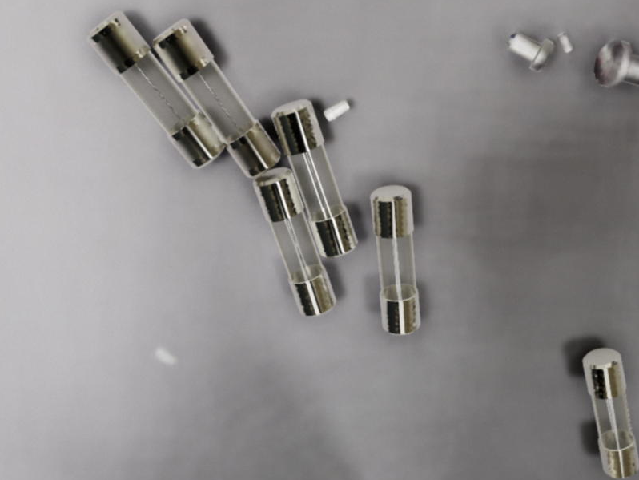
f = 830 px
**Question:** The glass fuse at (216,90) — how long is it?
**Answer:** around 0.020 metres

